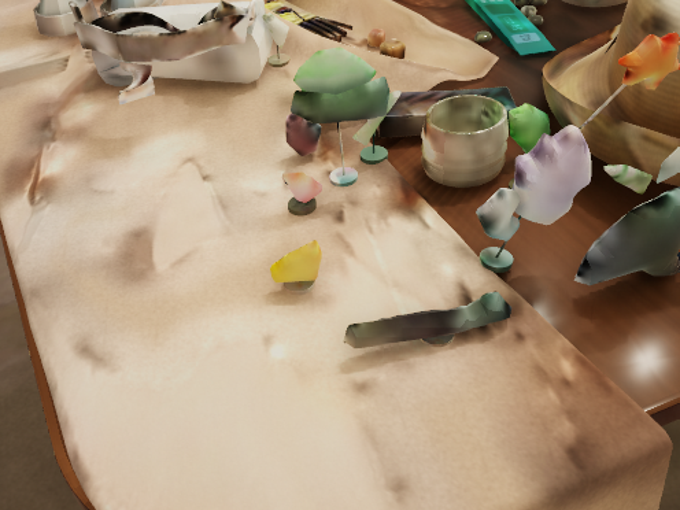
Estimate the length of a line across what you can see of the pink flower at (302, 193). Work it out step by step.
Real size ≈ 3.6 cm
Opposite edges: (301, 171), (304, 215)
Size in pixels = √((304 − 301)² + (215 − 171)²) = 44 px
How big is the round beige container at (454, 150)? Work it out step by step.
Real size ≈ 8.0 cm
Opposite edges: (464, 94), (464, 187)
Size in pixels = 187 − 94 = 93 px
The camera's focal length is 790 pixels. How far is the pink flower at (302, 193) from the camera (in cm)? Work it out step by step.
Distance from the camera = focal length × real size / size in pixels = 790 × 3.6 / 44 = 64.6 cm
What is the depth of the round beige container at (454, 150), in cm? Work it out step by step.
Distance from the camera = focal length × real size / size in pixels = 790 × 8.0 / 93 = 68.0 cm
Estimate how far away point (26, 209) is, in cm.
71.2
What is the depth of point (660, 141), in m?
0.555
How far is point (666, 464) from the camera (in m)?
0.462
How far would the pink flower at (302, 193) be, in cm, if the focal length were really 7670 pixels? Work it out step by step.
Distance from the camera = focal length × real size / size in pixels = 7670 × 3.6 / 44 = 627.5 cm
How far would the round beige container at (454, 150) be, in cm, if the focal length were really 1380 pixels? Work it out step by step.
Distance from the camera = focal length × real size / size in pixels = 1380 × 8.0 / 93 = 118.7 cm
